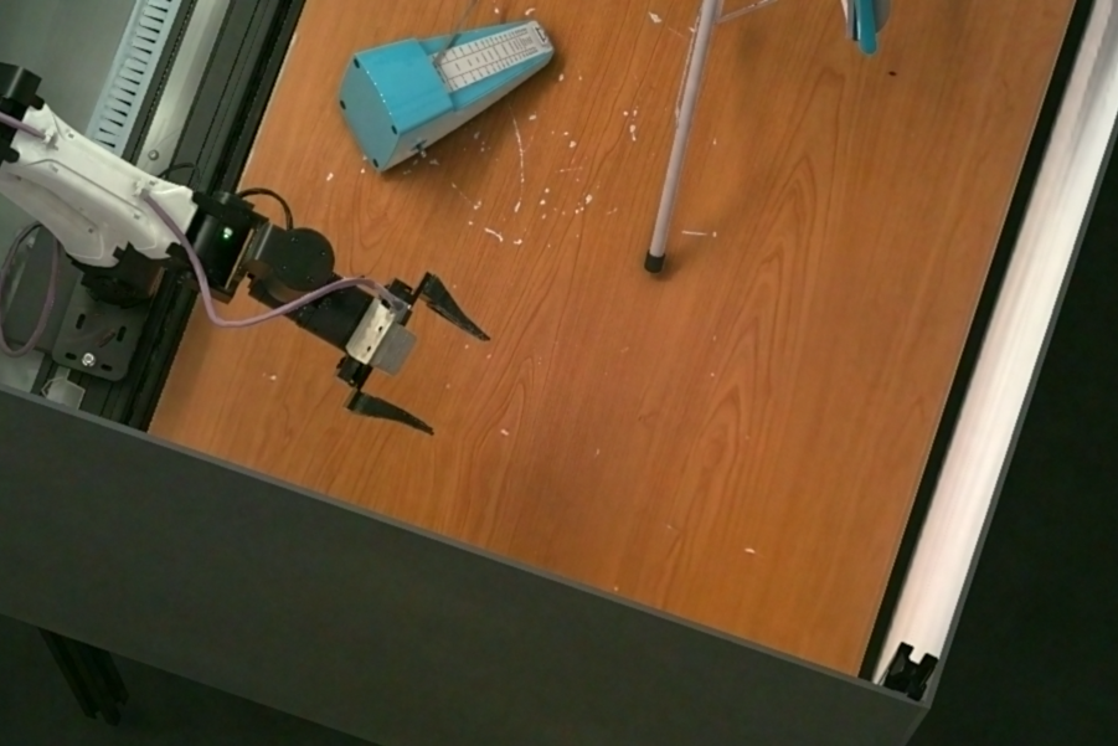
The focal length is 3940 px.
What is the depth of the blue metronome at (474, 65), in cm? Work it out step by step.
True size ≈ 20.9 cm
Edges: (347, 124), (547, 33)
Size in the image = √((547 - 347)² + (124 - 33)²) = 220 px
Depth = focal length × true size / size in the image = 3940 × 20.9 / 220 = 374.3 cm
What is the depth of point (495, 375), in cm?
372.2
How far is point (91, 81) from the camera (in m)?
3.777
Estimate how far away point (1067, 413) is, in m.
4.518
